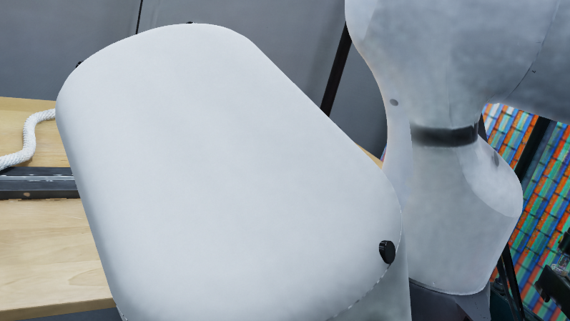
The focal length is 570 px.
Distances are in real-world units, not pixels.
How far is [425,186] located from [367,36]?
0.114m

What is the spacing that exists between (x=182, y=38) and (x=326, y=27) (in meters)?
1.281

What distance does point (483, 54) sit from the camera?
0.370 metres

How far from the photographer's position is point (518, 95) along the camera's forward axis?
1.283ft

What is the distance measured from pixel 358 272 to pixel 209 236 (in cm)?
4.4

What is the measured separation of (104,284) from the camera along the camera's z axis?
25.27 inches

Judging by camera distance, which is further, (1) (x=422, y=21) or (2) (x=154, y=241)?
(1) (x=422, y=21)

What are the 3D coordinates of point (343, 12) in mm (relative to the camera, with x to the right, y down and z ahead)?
(153, -386, 1498)

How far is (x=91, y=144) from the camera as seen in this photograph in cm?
21.0

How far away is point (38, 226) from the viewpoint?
710 mm

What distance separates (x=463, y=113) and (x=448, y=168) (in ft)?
0.131

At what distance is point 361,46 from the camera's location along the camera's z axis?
1.327ft

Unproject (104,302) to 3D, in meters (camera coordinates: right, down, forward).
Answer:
(-0.196, 0.154, 0.624)

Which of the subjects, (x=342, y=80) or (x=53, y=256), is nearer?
(x=53, y=256)

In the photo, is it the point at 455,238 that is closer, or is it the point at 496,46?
the point at 496,46

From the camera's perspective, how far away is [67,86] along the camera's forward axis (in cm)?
24.6

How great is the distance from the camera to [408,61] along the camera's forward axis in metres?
0.385
